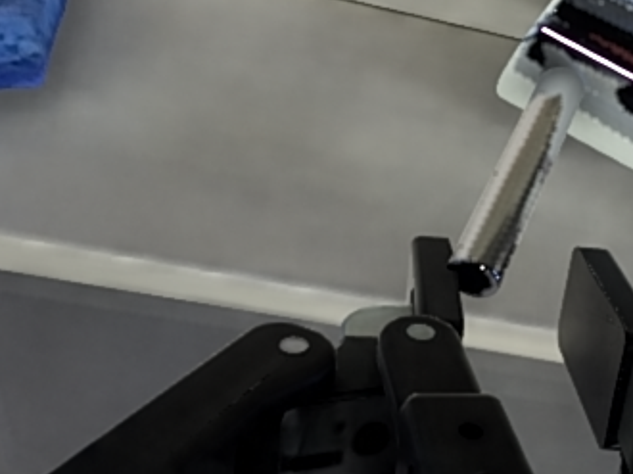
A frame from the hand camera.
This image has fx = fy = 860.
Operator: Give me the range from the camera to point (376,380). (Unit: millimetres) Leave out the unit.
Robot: 123
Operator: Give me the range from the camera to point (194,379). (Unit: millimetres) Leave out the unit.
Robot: 111
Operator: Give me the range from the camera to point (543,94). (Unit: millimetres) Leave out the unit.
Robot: 175
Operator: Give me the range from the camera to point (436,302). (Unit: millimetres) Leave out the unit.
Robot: 139
